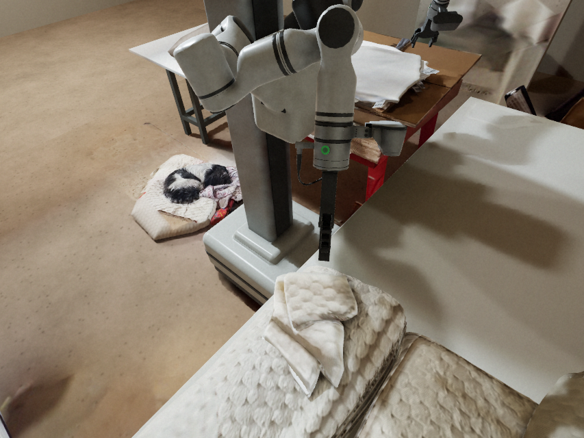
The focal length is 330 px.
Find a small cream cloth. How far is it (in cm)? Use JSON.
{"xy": [298, 327], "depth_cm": 53.6}
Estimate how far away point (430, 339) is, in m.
0.549
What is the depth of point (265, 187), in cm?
127.9
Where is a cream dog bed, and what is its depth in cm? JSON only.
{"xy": [149, 209], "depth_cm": 206.4}
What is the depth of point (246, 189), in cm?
137.6
